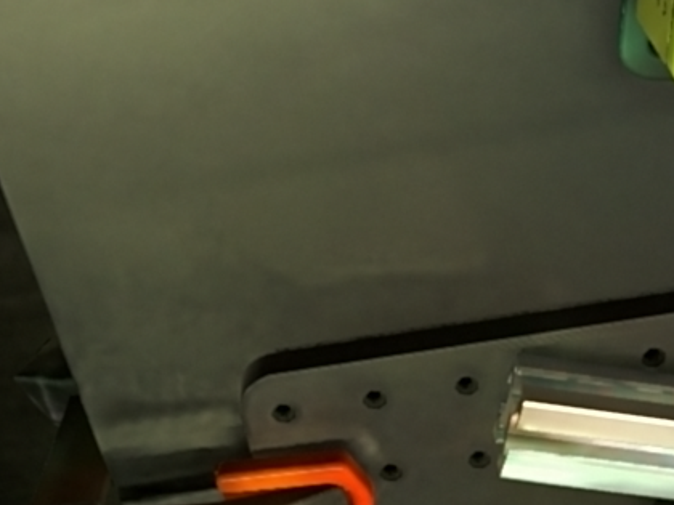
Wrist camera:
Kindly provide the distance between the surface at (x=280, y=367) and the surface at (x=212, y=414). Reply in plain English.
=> 31mm
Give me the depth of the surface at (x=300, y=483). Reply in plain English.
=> 330mm.
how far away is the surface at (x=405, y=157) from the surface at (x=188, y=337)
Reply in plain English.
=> Somewhere around 79mm.
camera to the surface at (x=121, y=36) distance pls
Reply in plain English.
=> 299mm or so.
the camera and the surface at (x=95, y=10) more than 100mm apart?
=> yep
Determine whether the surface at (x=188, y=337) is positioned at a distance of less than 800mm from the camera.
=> yep
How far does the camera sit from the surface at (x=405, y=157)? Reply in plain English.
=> I'd say 311mm.
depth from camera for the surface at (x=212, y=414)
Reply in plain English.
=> Looks like 348mm.
